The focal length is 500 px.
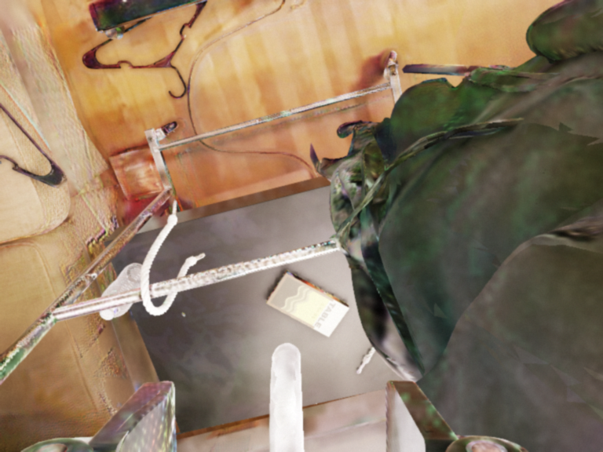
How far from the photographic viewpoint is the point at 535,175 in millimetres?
399

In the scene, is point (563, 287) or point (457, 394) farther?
point (457, 394)

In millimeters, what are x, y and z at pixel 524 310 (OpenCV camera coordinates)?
(143, 54, 319)

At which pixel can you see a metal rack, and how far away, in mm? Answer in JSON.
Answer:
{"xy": [25, 342], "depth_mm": 666}

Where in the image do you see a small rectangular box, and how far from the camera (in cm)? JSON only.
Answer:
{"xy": [288, 295], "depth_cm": 117.2}

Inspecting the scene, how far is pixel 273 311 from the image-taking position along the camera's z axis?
1.205m

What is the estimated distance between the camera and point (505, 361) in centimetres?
32.4

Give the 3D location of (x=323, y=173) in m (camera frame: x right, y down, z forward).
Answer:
(0.047, -0.114, 1.069)

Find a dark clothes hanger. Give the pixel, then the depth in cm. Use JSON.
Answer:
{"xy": [57, 178], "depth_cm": 110.4}

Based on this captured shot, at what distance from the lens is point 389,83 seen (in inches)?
53.42

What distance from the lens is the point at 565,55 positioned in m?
0.512

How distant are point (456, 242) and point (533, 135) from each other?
12.2 centimetres

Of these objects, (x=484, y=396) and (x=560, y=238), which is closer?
(x=560, y=238)

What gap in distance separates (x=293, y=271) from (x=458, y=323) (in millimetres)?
815

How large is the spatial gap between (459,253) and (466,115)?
0.325 meters

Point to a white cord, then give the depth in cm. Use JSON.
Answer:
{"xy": [143, 284], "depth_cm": 71.8}

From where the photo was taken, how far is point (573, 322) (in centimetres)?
29.1

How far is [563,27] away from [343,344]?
909mm

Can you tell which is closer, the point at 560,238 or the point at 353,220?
the point at 560,238

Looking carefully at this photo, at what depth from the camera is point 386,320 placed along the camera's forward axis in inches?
23.77

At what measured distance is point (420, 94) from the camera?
858 millimetres
